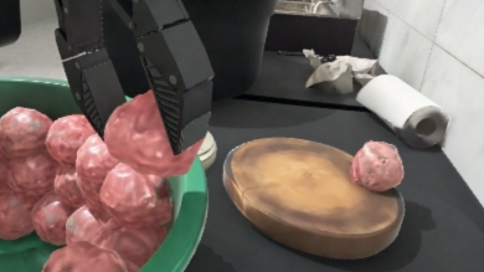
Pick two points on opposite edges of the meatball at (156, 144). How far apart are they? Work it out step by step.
Actual size ≈ 6.3 cm
Opposite edges: (115, 109), (187, 171)
Size in pixels = sqrt((187 - 115)^2 + (171 - 109)^2) = 95 px
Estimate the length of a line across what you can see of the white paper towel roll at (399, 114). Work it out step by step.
Actual size ≈ 8.5 cm
Opposite edges: (389, 127), (419, 92)
Size in pixels = sqrt((419 - 389)^2 + (127 - 92)^2) = 46 px
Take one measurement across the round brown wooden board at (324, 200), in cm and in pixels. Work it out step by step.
Actual size ≈ 23.7 cm
Opposite edges: (223, 167), (400, 226)
Size in pixels = sqrt((400 - 223)^2 + (226 - 167)^2) = 187 px
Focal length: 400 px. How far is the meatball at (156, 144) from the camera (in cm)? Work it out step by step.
Distance = focal length * actual size / size in pixels = 400 * 6.3 / 95 = 26.5 cm
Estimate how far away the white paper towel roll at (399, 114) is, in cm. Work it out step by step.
Distance = focal length * actual size / size in pixels = 400 * 8.5 / 46 = 73.9 cm
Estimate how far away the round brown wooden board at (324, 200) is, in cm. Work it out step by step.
Distance = focal length * actual size / size in pixels = 400 * 23.7 / 187 = 50.7 cm
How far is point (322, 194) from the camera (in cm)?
53.6
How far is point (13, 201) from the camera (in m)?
0.466
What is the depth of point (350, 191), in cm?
54.5
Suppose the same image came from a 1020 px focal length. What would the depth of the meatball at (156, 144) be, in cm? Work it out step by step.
Distance = focal length * actual size / size in pixels = 1020 * 6.3 / 95 = 67.6 cm
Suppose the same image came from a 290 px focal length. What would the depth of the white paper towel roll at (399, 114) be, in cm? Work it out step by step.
Distance = focal length * actual size / size in pixels = 290 * 8.5 / 46 = 53.6 cm
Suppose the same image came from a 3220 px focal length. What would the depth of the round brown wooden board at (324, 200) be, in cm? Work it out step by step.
Distance = focal length * actual size / size in pixels = 3220 * 23.7 / 187 = 408.1 cm
